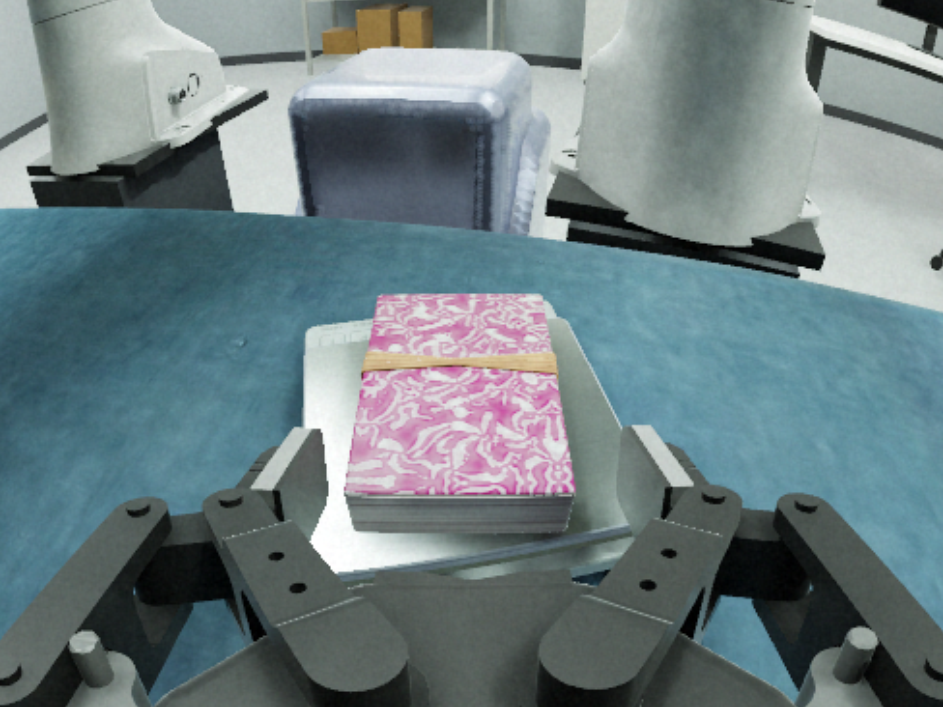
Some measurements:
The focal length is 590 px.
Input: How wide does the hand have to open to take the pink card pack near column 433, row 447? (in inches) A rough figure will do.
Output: 2 inches
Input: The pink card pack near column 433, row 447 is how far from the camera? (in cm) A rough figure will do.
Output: 16 centimeters
